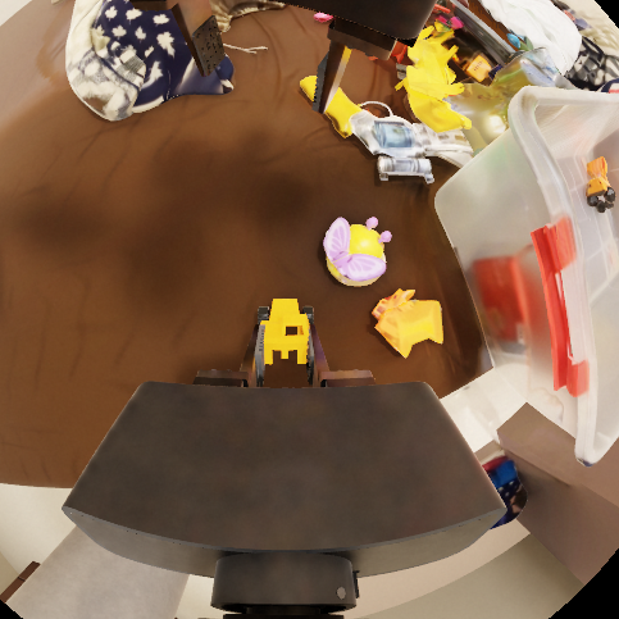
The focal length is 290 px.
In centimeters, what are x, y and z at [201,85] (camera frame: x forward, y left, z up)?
(24.4, 11.8, 25.4)

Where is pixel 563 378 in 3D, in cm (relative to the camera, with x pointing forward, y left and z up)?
(14.8, -18.0, -5.2)

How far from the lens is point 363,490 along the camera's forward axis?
7.6 cm

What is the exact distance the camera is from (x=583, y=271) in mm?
117

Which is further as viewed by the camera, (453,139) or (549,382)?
(453,139)

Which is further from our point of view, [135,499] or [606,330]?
[606,330]

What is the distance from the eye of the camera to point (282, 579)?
5.0cm

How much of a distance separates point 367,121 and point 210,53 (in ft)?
0.594

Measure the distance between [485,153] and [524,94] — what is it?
2.57 inches

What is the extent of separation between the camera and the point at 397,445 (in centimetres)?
9.3

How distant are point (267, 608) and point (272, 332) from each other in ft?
0.521

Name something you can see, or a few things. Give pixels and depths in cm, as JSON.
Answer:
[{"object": "clear plastic storage bin", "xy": [560, 345], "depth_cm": 14.4}, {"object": "butterfly toy", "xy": [359, 246], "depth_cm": 24.3}, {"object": "yellow toy truck", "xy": [274, 328], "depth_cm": 19.7}]

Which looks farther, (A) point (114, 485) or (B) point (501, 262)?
(B) point (501, 262)

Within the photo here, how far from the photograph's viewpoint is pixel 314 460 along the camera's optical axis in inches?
3.42

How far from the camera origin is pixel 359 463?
3.39 inches

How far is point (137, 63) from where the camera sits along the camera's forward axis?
209 mm

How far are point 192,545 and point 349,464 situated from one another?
0.177ft

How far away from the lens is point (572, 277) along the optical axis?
0.120m
